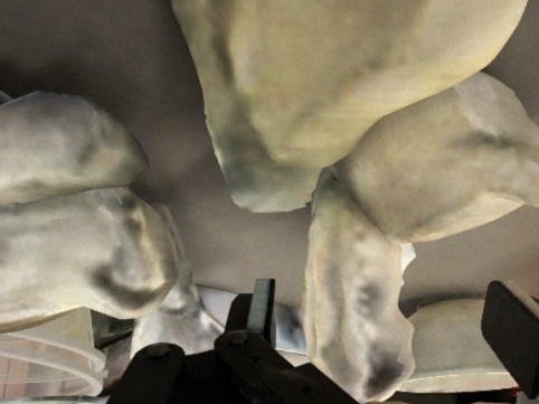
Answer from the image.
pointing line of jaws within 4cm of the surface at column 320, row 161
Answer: No
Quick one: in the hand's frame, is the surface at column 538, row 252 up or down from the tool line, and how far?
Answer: Shift 4.1cm down.
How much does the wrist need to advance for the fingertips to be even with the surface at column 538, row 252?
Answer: The surface at column 538, row 252: 15.0cm.
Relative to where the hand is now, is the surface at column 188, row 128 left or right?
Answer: Going by the photo, left.
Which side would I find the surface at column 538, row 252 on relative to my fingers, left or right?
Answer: Looks like right.
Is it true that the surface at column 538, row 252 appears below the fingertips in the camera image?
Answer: No.
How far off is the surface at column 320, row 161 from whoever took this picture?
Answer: Approximately 15.7cm.
